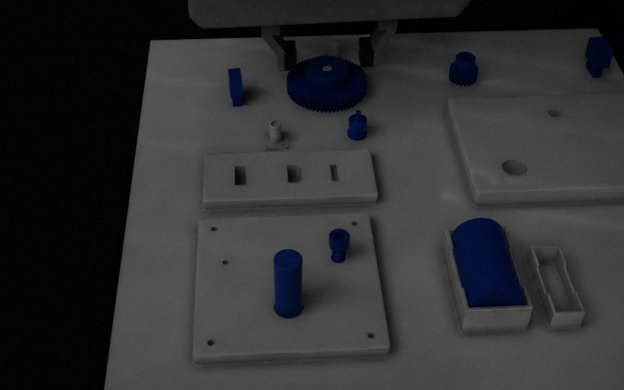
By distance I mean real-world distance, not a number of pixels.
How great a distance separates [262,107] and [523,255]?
0.754 ft

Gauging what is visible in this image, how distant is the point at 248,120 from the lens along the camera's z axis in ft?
2.12

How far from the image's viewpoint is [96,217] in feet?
1.90

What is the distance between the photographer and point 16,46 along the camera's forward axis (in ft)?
2.39

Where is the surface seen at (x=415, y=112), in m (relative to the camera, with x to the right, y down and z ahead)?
(0.079, -0.063, 0.656)

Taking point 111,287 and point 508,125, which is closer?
point 111,287

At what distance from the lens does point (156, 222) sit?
22.28 inches

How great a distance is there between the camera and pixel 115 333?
0.50m

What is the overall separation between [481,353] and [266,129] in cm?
24.1

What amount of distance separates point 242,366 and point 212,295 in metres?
0.05

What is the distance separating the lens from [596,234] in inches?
22.11

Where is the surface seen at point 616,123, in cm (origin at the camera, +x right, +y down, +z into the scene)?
(22.1, -5.2, 62.6)

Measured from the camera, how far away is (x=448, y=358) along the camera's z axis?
0.49 m

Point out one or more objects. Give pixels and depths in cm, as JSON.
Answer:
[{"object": "small blue bolt", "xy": [335, 241], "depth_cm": 51.7}, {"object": "blue peg", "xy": [287, 286], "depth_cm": 48.0}, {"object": "blue rectangular block", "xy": [594, 65], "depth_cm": 68.2}]

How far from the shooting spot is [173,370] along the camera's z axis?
0.48 m

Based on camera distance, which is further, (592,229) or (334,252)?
(592,229)

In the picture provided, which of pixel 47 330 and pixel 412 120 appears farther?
pixel 412 120

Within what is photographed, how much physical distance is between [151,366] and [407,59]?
0.35 m
